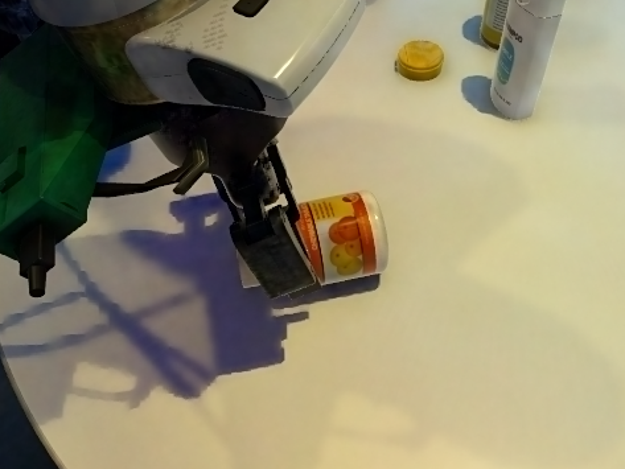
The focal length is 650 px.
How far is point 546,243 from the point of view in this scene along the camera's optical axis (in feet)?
1.50

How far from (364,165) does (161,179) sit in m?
0.27

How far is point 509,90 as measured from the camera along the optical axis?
517 mm

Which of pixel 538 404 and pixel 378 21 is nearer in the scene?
pixel 538 404

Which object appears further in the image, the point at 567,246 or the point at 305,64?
the point at 567,246

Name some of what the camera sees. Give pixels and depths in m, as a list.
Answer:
- white bottle [513, 90]: 0.514 m

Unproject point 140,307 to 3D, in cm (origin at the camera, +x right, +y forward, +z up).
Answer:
(-11.7, 43.7, -4.9)

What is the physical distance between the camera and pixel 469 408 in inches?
15.15

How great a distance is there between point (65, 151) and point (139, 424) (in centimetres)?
19.2

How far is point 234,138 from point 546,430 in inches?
9.55

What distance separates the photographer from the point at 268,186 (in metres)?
0.33

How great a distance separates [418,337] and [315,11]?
0.785 ft

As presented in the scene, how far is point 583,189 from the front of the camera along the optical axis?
1.591ft

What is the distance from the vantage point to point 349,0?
246 mm

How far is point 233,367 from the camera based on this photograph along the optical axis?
407 mm

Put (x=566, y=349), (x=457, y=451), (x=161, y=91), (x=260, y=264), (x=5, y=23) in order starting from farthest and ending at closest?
1. (x=5, y=23)
2. (x=566, y=349)
3. (x=457, y=451)
4. (x=260, y=264)
5. (x=161, y=91)

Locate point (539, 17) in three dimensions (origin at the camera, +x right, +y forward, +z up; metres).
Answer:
(0.159, 0.458, 0.152)

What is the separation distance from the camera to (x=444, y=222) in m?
0.47
